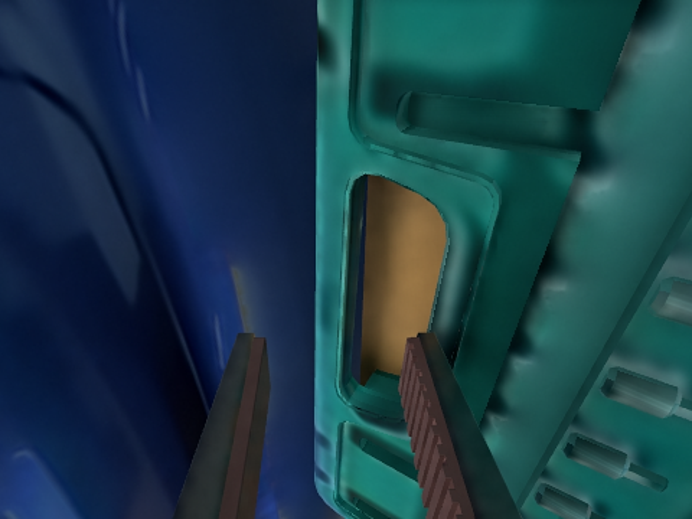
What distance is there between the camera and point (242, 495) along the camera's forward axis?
0.066m

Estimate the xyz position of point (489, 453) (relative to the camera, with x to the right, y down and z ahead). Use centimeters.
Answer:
(2.6, 3.5, 7.3)

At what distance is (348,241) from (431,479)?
0.194 feet

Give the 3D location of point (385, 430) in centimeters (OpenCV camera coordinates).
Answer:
(1.3, 5.9, 13.7)

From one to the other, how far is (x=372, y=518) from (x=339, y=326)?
11.0cm

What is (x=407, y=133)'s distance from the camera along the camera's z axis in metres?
0.090

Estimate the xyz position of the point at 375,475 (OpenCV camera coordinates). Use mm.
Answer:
(12, 88, 160)

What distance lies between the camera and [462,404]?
0.268 ft

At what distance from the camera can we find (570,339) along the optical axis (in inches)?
4.00

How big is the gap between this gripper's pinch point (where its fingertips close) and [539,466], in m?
0.072

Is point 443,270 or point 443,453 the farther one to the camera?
point 443,270

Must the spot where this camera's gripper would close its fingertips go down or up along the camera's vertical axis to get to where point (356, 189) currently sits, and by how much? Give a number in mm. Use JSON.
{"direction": "up", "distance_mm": 46}

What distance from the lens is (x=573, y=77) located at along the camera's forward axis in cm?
7.1

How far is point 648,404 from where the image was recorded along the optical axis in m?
0.088

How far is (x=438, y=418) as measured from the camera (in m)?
0.080

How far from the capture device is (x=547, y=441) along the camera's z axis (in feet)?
0.393

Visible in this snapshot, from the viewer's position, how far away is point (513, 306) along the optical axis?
9.6cm

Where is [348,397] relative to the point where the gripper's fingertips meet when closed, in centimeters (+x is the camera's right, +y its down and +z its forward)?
(0.4, 2.3, 4.0)

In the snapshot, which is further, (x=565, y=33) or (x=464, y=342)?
(x=464, y=342)

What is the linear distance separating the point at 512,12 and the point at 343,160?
0.141 feet

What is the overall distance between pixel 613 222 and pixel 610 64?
0.106ft

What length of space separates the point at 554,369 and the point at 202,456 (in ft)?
0.294

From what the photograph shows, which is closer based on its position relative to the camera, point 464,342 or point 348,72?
point 348,72

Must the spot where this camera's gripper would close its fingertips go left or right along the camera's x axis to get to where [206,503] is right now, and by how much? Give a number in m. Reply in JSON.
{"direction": "left", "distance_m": 0.020}
